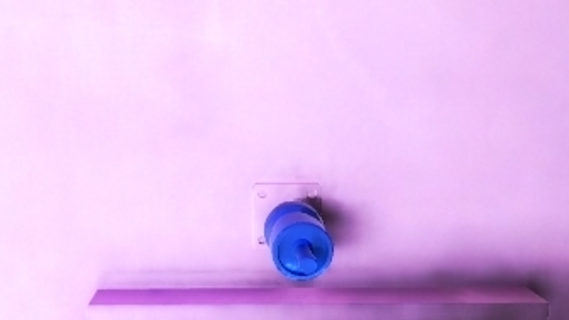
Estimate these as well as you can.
How much length does the blue cylindrical connector have? Report lengths in mm. Answer in a sentence.
I make the blue cylindrical connector about 18 mm.

How wide must the gripper open to fit around the blue cylindrical connector? Report lengths in mm. Tell me briefly.
The blue cylindrical connector: about 12 mm.

Estimate the distance from the camera to the blue cylindrical connector. Report lengths in mm. Answer in a sentence.
The depth is 94 mm.

